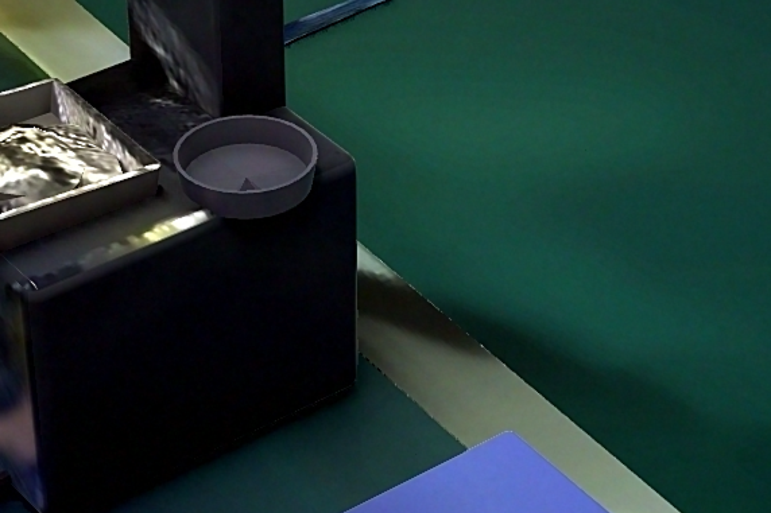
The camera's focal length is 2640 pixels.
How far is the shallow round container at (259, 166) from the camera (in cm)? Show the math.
Real size ≈ 4.6 cm
Edge pixels: (176, 172), (316, 161)
Apparent size = √((316 - 176)² + (172 - 161)²) = 140 px
Depth = focal length × real size / apparent size = 2640 × 4.6 / 140 = 86.7 cm
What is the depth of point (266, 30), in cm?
89.9
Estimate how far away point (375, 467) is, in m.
0.923
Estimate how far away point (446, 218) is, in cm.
105.2
